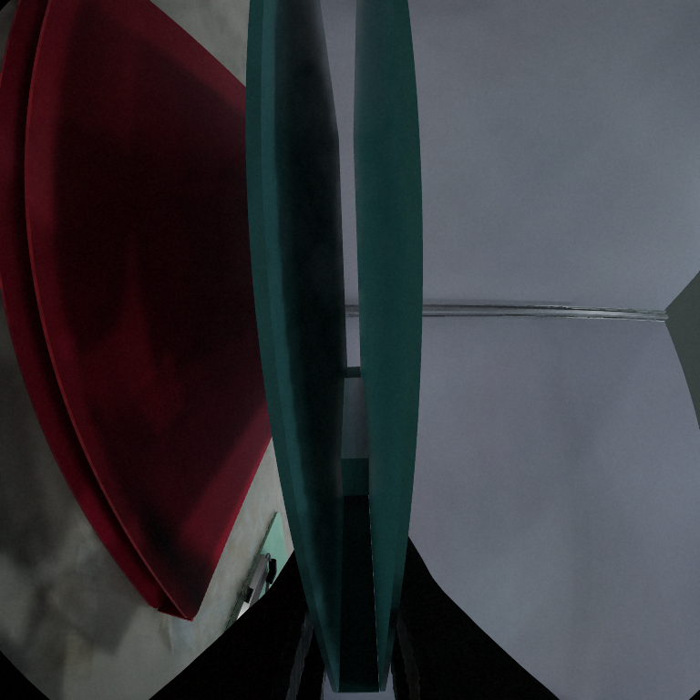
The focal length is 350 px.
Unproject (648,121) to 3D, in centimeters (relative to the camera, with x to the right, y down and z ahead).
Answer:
(43.4, -33.2, 29.3)

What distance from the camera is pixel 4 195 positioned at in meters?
0.05

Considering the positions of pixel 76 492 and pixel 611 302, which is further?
pixel 611 302

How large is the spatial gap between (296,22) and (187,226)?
0.320 ft

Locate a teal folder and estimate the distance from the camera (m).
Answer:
(345, 461), 0.166 m

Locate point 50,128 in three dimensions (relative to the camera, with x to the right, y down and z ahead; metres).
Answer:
(-0.070, -0.052, 0.048)

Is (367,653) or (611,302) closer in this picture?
(367,653)

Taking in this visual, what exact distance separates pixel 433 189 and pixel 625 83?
34.1cm

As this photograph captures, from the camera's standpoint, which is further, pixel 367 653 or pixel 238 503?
pixel 238 503

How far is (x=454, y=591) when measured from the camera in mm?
488

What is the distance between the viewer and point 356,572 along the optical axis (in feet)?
0.43

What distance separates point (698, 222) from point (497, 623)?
87.4 centimetres

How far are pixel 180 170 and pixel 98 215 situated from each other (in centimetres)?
5.2

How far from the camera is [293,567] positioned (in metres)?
0.07

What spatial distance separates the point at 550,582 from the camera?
0.47 metres

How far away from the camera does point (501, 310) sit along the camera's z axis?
0.72 meters

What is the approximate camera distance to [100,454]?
0.07 metres

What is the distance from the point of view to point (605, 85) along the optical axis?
27.1 centimetres
